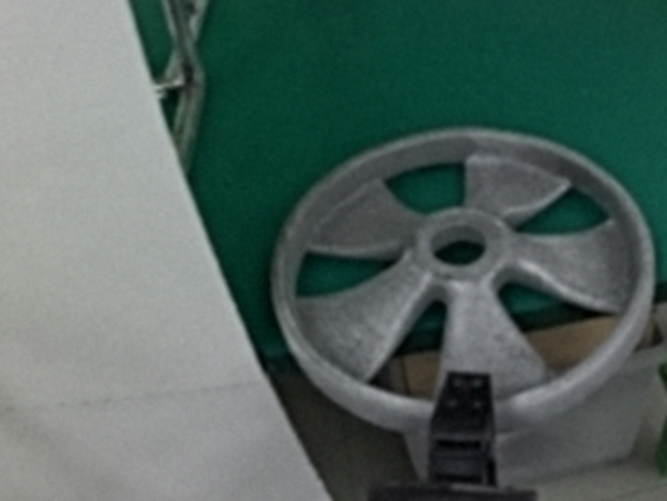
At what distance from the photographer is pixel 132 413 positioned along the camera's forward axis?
0.575m

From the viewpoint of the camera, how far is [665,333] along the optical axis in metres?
1.002

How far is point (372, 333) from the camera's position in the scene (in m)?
0.511

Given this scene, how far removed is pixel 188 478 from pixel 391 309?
0.975 ft

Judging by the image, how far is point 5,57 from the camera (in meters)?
0.350

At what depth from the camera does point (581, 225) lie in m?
0.564

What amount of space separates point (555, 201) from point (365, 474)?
3.021 ft

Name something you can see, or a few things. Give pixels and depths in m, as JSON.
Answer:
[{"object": "gray spoked wheel", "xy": [501, 188], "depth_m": 0.592}]

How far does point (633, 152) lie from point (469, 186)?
0.545 feet

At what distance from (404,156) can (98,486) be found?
44.8cm

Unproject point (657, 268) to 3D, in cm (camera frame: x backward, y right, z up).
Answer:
(-51.4, 25.2, -1.8)

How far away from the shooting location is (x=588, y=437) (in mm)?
1170

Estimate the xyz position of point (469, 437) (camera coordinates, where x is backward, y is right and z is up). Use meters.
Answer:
(-0.375, 0.071, -0.103)

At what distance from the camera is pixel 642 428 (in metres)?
1.291

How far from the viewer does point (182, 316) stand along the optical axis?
49.2 cm
